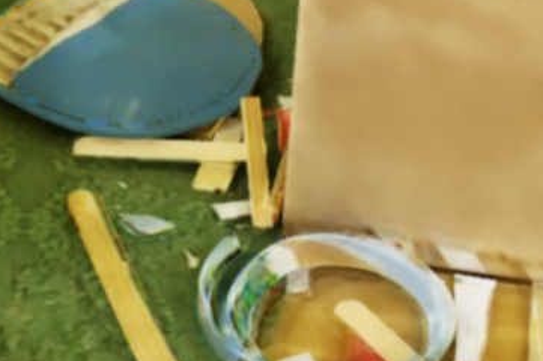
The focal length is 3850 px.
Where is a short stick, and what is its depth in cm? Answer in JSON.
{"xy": [92, 143], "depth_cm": 109.4}
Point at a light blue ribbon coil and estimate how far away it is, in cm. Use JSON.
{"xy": [269, 268], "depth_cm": 104.6}
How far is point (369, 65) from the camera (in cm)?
103.1
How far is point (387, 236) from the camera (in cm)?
105.9
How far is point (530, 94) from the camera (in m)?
1.024
